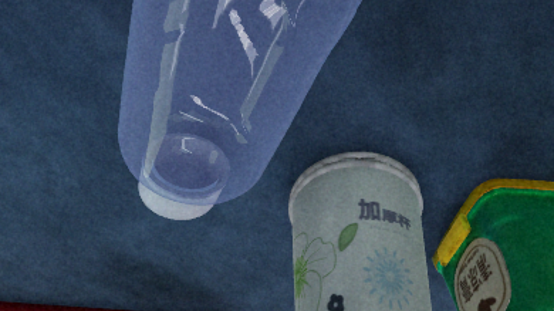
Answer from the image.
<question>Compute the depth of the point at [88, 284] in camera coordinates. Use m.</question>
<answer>~0.29 m</answer>
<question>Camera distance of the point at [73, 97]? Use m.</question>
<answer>~0.16 m</answer>
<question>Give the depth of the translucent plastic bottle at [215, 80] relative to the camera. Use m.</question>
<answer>~0.08 m</answer>
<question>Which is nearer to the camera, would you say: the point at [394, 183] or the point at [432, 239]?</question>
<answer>the point at [394, 183]</answer>
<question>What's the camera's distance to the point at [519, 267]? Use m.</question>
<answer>~0.13 m</answer>
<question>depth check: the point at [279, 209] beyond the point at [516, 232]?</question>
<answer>yes</answer>
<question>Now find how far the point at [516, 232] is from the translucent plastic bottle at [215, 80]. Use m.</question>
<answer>~0.15 m</answer>
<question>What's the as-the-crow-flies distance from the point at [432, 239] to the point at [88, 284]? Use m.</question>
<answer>~0.26 m</answer>
